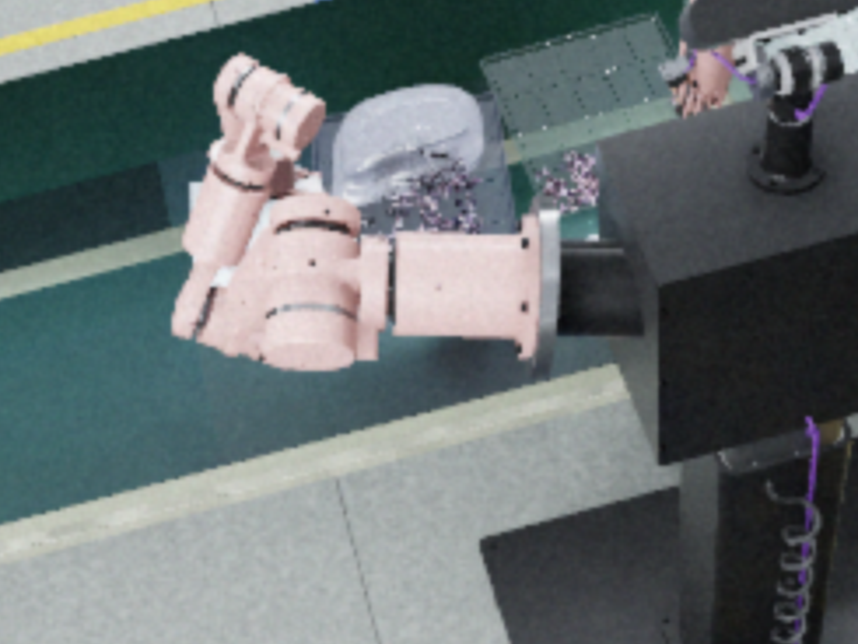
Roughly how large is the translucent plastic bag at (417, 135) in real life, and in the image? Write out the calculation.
True size ≈ 20.1 cm
Edge pixels: (333, 162), (482, 116)
Apparent size = √((482 − 333)² + (162 − 116)²) = 156 px
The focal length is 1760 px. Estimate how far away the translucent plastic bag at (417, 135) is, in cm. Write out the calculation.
Distance = focal length × true size ÷ apparent size = 1760 × 20.1 ÷ 156 = 226.8 cm
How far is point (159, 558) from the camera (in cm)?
288.7
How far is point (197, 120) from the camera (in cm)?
238.5
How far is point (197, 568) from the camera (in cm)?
286.6
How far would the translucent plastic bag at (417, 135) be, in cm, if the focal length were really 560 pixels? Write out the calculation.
Distance = focal length × true size ÷ apparent size = 560 × 20.1 ÷ 156 = 72.2 cm
